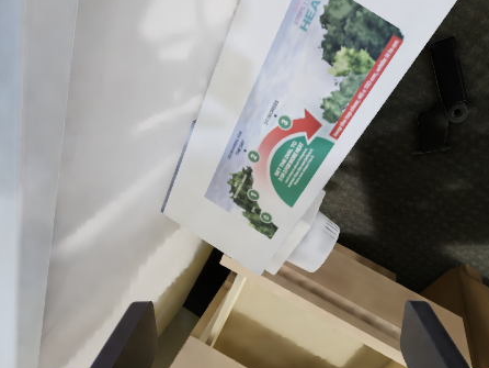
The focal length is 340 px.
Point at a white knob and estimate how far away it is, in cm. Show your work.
Position in the image: (317, 253)
Edge pixels: (300, 268), (331, 220)
Size in the image = √((331 − 300)² + (268 − 220)²) = 57 px
True size ≈ 5.8 cm
Distance from the camera = focal length × true size ÷ size in the image = 340 × 5.8 ÷ 57 = 34.6 cm
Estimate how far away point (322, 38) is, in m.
0.227
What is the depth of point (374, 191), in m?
0.935
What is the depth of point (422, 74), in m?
0.767
